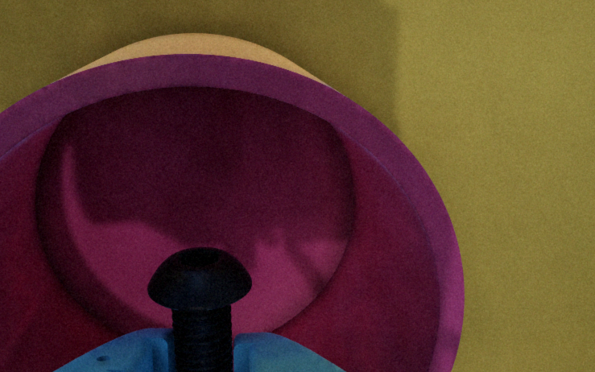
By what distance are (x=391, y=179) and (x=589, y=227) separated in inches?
3.77

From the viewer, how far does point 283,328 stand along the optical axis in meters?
0.144

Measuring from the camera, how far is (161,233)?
0.134 meters

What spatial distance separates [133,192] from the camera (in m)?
0.130

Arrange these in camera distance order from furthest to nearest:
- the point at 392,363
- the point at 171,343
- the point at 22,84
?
the point at 22,84 → the point at 392,363 → the point at 171,343

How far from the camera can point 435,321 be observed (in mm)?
90

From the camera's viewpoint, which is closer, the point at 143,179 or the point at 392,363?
the point at 392,363

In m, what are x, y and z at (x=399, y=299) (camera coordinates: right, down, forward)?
(0.019, 0.021, 0.106)

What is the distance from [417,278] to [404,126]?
5.2 centimetres

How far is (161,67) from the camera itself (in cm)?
7.1

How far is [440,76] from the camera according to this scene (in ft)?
0.451

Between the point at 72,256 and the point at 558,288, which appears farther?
the point at 558,288

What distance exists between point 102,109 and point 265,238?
0.047 meters

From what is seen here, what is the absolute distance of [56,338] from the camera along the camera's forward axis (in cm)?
11.9

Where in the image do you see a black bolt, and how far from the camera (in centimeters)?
(205, 291), 7.2 centimeters

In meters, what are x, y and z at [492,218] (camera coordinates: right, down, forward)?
(0.051, 0.009, 0.151)

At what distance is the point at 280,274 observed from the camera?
0.464 ft

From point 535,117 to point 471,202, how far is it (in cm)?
2.6
